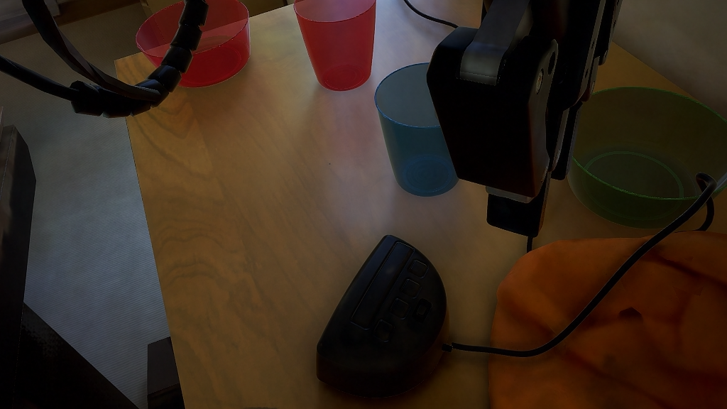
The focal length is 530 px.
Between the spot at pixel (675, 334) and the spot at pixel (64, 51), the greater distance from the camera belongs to the spot at pixel (675, 334).
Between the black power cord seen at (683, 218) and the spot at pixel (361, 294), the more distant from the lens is the spot at pixel (361, 294).
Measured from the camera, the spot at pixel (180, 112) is 53.9 centimeters away.
